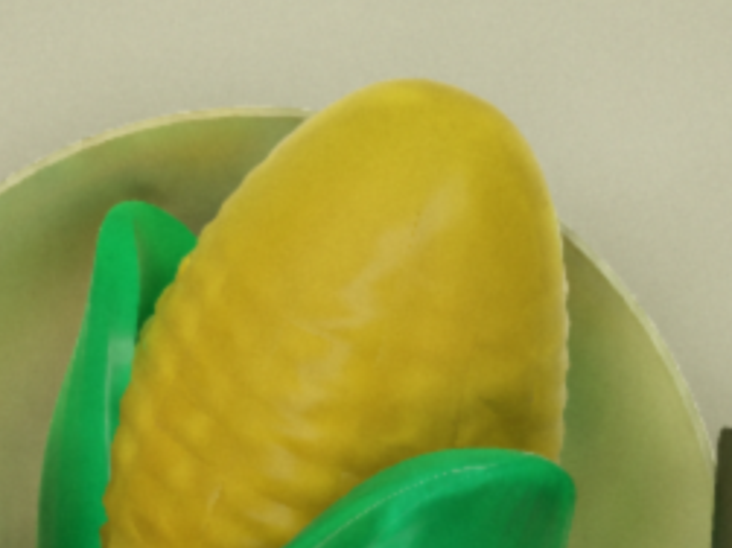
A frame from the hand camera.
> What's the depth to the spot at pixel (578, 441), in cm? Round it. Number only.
14
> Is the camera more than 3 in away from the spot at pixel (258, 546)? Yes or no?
Yes
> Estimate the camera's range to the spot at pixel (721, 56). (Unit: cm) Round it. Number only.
19
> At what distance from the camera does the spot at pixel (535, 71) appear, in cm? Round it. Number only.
18
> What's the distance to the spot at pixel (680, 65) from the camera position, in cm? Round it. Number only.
19
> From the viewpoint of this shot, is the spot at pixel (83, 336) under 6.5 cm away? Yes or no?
No
